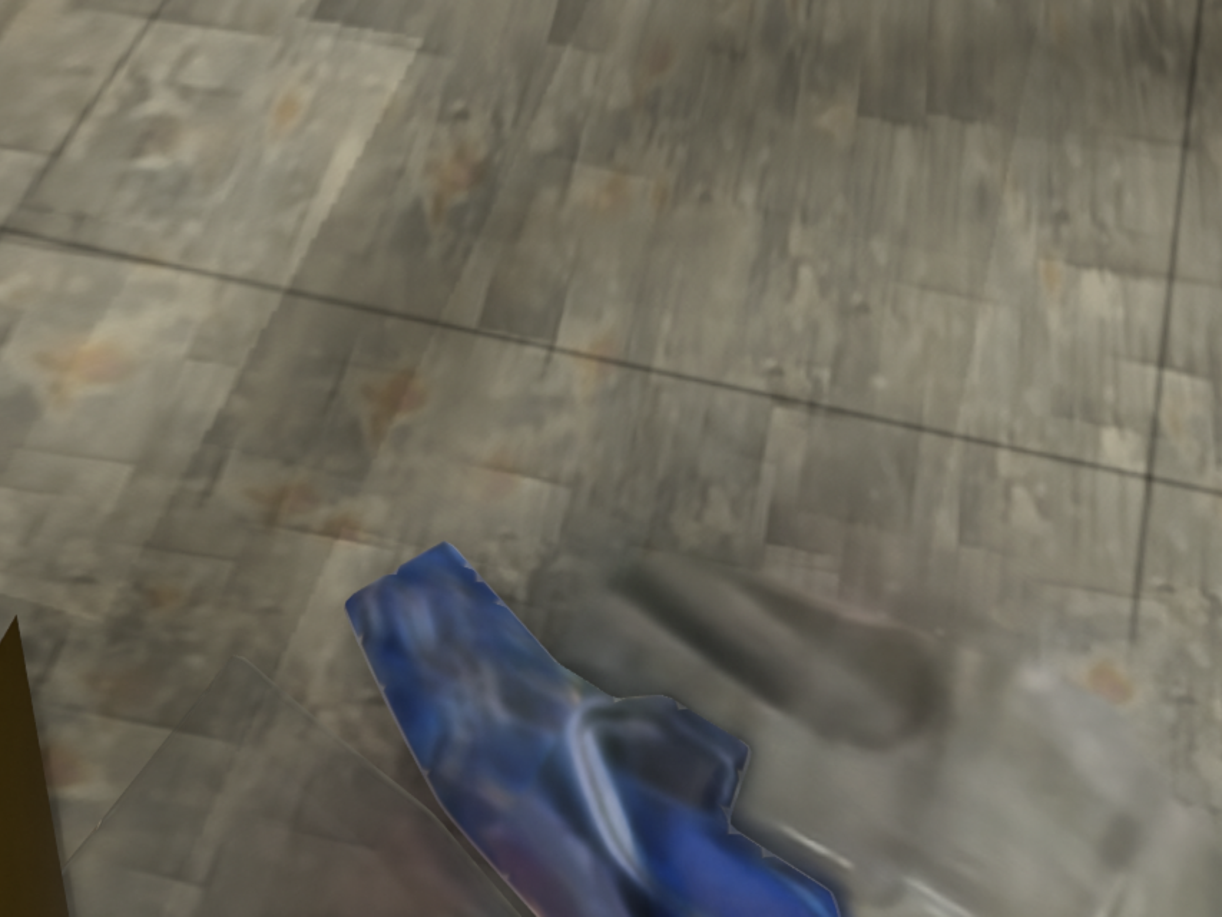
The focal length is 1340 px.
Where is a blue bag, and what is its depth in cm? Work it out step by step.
Position in the image: (621, 844)
Endpoints: (507, 885), (635, 696)
Size in the image = √((635 - 507)² + (885 - 696)²) = 228 px
Actual size ≈ 9.2 cm
Depth = focal length × actual size / size in the image = 1340 × 9.2 / 228 = 54.1 cm
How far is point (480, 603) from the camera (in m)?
0.563
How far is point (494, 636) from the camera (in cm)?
55.3
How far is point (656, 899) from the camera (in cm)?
49.0
